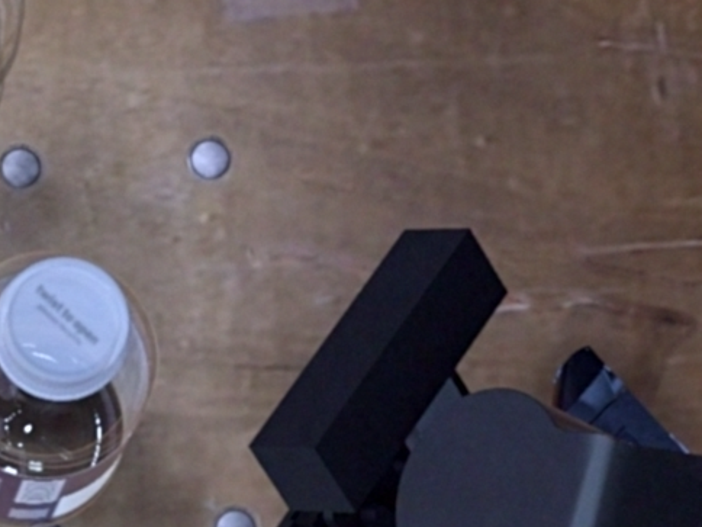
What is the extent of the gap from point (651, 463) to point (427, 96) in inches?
13.63

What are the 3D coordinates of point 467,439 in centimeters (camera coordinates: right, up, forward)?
(3.2, -4.8, 121.0)

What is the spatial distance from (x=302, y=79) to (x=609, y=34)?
0.353ft

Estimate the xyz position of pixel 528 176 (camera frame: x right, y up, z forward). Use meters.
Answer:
(0.060, 0.029, 1.513)

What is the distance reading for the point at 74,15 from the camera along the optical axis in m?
1.502

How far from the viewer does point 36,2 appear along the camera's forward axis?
1.502m

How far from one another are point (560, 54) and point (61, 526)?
0.236m

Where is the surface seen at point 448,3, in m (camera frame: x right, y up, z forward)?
(0.033, 0.088, 1.522)

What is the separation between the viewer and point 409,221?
1.504 metres

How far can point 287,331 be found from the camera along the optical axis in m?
1.490

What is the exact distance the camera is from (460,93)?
151.6cm

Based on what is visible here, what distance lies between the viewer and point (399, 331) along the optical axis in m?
1.253

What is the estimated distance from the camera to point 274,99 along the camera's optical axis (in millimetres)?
1506

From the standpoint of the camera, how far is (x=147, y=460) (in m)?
1.474

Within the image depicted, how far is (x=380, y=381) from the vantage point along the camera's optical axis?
124.7 cm

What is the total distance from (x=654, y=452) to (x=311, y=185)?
30.0 cm
